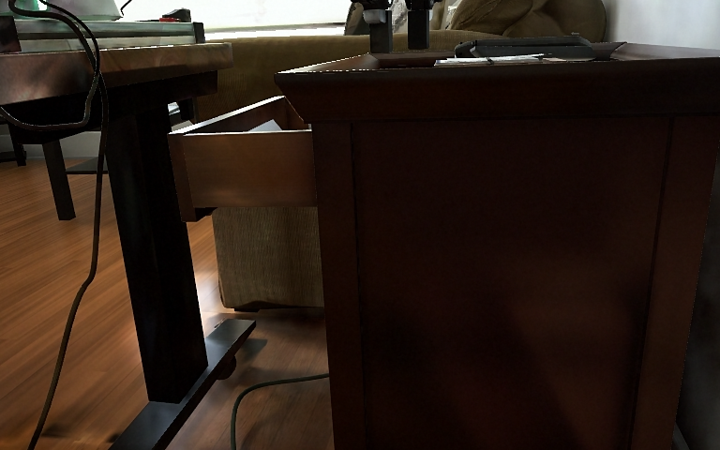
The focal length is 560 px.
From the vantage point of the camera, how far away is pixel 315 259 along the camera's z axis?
141.4 centimetres

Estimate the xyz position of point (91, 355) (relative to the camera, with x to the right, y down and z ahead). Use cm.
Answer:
(-66.2, 32.3, 138.5)

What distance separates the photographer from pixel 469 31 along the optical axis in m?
1.231

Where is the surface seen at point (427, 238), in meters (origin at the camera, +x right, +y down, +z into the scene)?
(0.069, 0.014, 0.577)

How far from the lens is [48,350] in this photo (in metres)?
1.420

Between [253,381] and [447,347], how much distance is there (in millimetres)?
753

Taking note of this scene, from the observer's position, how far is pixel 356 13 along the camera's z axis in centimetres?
238.1

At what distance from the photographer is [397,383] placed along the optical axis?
63.9 cm

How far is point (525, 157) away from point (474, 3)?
80.3cm

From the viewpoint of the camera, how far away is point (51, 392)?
2.578 feet

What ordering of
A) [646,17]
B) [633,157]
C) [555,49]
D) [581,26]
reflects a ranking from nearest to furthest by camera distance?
1. [633,157]
2. [555,49]
3. [646,17]
4. [581,26]

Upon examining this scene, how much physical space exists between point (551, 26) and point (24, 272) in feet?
5.965

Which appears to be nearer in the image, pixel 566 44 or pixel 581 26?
pixel 566 44

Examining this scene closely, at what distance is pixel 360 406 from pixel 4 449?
0.831 metres

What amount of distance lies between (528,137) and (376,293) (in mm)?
225

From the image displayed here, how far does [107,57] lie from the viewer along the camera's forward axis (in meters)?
0.744

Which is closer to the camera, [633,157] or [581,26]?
[633,157]

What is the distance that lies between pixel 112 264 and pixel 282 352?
3.014 ft

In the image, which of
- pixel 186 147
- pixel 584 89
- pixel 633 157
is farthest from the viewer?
pixel 186 147

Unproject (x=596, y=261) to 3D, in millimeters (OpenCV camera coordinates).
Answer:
(233, 36, 553)

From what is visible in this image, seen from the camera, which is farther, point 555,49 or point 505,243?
point 555,49

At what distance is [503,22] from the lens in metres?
1.210

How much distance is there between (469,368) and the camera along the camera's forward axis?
61.6 cm
